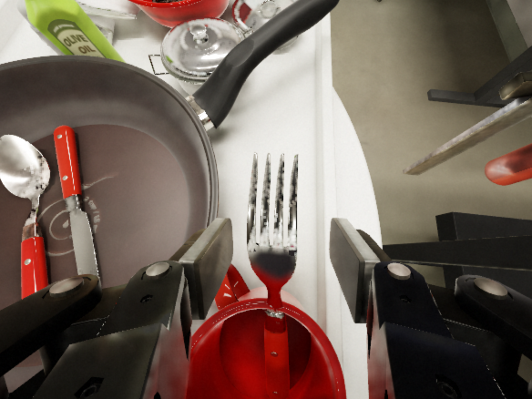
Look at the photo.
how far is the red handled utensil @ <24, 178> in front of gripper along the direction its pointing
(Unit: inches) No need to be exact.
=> 4 in more.
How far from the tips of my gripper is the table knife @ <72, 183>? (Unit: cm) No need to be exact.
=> About 23 cm straight-line.
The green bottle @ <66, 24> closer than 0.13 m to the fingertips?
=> no
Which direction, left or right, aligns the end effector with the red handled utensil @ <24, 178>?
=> Hmm, left.
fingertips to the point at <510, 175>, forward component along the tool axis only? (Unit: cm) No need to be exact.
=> It's 11 cm.
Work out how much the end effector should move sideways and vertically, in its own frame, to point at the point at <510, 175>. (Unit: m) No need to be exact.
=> Go 0.22 m right and 0.01 m up.
